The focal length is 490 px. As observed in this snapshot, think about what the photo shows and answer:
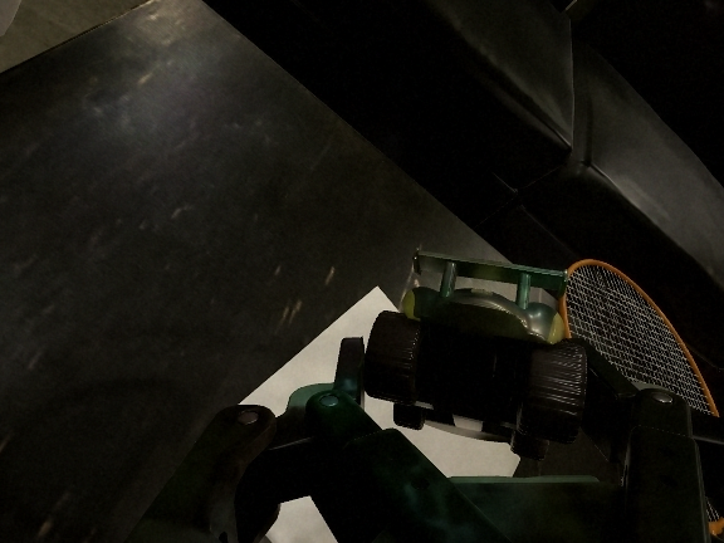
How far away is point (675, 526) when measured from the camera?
0.074m

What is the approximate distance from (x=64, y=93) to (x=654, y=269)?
87.5cm

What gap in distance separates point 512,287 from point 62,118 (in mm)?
366

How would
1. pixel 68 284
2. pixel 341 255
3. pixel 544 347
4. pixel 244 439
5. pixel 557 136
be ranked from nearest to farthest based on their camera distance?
pixel 244 439 → pixel 544 347 → pixel 68 284 → pixel 341 255 → pixel 557 136

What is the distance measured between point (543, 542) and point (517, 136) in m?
0.744

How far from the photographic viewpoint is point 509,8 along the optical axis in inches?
33.89

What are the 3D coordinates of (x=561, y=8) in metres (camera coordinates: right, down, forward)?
(0.440, -0.580, 1.066)

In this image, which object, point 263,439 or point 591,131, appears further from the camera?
point 591,131

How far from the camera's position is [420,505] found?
80mm

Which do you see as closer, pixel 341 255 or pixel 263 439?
pixel 263 439

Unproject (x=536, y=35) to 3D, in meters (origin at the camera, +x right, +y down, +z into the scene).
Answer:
(0.317, -0.428, 0.881)

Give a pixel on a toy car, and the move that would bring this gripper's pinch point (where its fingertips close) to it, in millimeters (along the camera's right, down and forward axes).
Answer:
[515,356], offset (10, -5, -30)

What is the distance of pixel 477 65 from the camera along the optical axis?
71.1cm

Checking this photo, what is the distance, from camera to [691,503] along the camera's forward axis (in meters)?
0.078

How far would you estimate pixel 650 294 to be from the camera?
2.853 feet

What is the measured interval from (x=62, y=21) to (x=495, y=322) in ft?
3.019

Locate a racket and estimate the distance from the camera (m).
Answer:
(683,346), 0.620 m

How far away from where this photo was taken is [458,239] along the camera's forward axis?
1.451 feet

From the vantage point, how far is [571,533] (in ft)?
0.266
